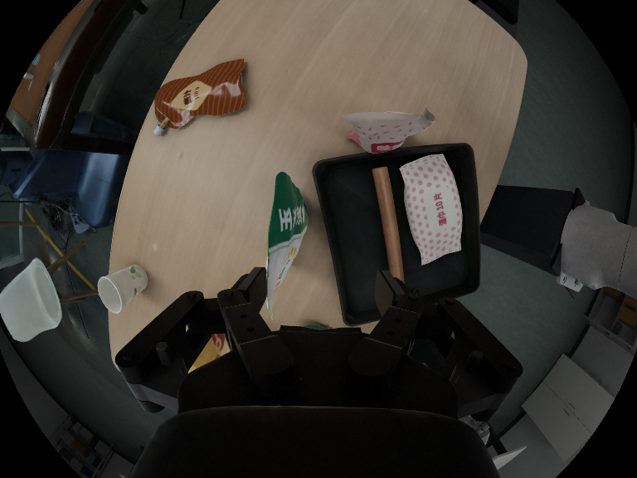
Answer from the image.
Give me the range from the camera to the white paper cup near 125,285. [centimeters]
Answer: 32.3 centimeters.
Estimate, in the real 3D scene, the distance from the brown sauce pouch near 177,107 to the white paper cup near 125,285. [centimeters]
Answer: 33.9 centimeters.
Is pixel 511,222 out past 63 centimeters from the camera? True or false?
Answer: False.
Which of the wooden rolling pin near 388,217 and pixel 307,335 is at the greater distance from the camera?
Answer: The wooden rolling pin near 388,217.
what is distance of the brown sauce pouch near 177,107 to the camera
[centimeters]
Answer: 31.5 centimeters.
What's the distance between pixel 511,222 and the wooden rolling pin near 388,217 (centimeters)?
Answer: 32.6 centimeters.
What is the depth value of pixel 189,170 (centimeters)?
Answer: 35.4 centimeters.
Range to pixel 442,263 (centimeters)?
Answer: 39.7 centimeters.
